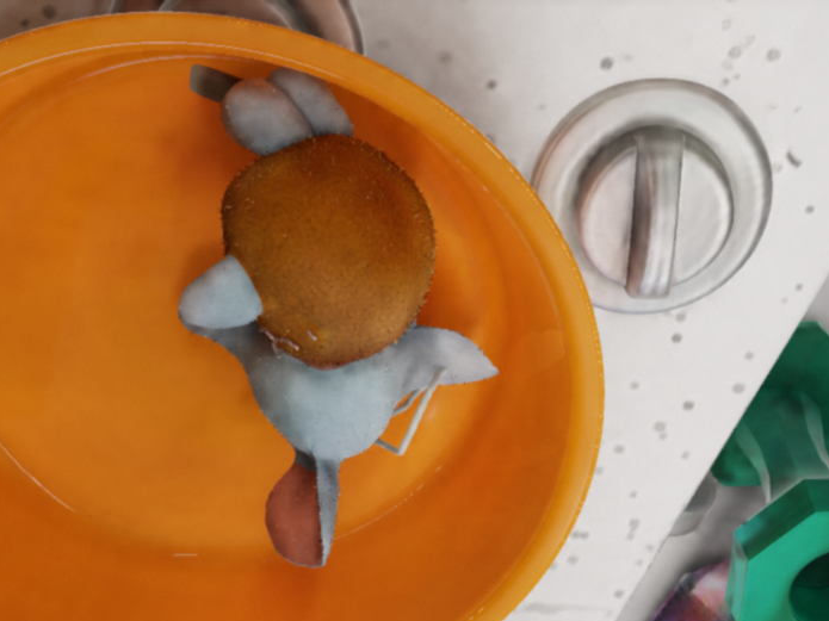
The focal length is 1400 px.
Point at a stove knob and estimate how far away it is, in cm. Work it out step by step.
Pixel: (650, 224)
Opposite edges: (595, 268), (713, 150)
Size in pixels = √((713 - 595)² + (268 - 150)²) = 167 px
Real size ≈ 3.4 cm
Depth = focal length × real size / size in pixels = 1400 × 3.4 / 167 = 28.5 cm
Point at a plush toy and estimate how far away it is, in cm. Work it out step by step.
Pixel: (298, 279)
Opposite edges: (231, 85), (381, 446)
Size in pixels = √((381 - 231)² + (446 - 85)²) = 391 px
Real size ≈ 7.6 cm
Depth = focal length × real size / size in pixels = 1400 × 7.6 / 391 = 27.2 cm
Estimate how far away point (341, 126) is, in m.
0.27
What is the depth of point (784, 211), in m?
0.31
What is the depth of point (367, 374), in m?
0.27
